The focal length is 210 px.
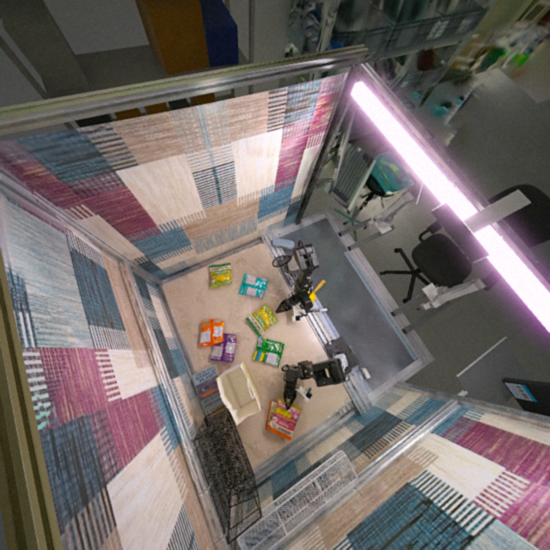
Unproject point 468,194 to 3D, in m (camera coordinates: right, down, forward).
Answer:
(0.505, -0.209, 0.553)

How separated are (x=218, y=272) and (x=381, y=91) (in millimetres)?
1095

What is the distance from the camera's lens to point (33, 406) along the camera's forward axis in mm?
318

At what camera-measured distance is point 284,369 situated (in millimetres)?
1220

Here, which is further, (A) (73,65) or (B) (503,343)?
(A) (73,65)

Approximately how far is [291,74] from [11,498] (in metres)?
0.98

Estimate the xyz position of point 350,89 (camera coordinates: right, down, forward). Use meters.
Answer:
(0.255, -0.629, 0.721)

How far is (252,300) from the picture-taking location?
132.5 centimetres

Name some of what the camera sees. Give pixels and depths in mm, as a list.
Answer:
- snack bag [279, 418]: 1072 mm
- black mesh shelf rack [222, 504]: 748 mm
- white wire basket [281, 504]: 727 mm
- paper bag [241, 399]: 1145 mm

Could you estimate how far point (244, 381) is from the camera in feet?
3.85

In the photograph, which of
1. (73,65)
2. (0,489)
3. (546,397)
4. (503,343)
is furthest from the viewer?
(73,65)

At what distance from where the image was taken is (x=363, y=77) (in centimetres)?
67.4

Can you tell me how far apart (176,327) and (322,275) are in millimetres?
973

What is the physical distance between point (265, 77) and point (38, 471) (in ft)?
2.95

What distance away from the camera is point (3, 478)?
0.883 feet

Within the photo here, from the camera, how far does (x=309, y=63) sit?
23.45 inches

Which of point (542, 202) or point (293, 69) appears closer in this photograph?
point (293, 69)

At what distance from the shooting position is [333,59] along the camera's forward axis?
2.033 feet
